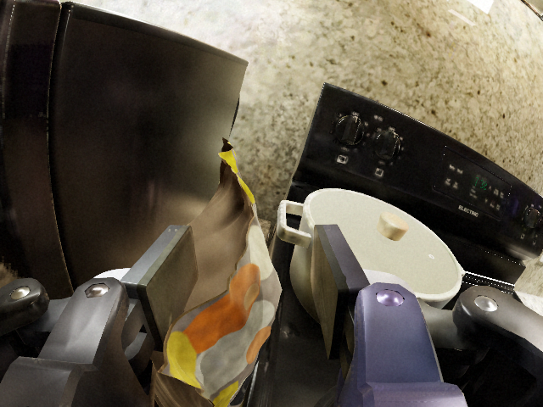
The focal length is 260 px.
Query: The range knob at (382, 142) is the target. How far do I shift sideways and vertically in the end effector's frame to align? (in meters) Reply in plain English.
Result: To line the gripper up with the range knob at (382, 142) in its own frame, it should move 0.20 m to the right and 0.02 m up.
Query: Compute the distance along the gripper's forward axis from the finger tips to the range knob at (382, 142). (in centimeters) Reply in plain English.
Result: The range knob at (382, 142) lies ahead of the gripper tips, along the gripper axis, by 35 cm.
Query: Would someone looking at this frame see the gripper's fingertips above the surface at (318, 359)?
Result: Yes.
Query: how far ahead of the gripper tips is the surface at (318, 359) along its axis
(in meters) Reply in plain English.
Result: Counting only the direction the gripper points, the surface at (318, 359) is ahead of the jaw tips by 0.13 m.
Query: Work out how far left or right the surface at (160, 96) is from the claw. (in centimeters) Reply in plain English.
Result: The horizontal offset in the image from the tool tip to the surface at (160, 96) is 9 cm to the left.
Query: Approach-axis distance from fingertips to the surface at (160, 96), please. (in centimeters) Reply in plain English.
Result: Moving straight along its axis, the tool tip reaches the level of the surface at (160, 96) after 13 cm.
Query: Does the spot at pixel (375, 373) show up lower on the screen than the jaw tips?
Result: Yes.
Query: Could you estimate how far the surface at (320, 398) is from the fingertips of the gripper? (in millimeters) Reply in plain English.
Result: The distance from the fingertips to the surface at (320, 398) is 240 mm.
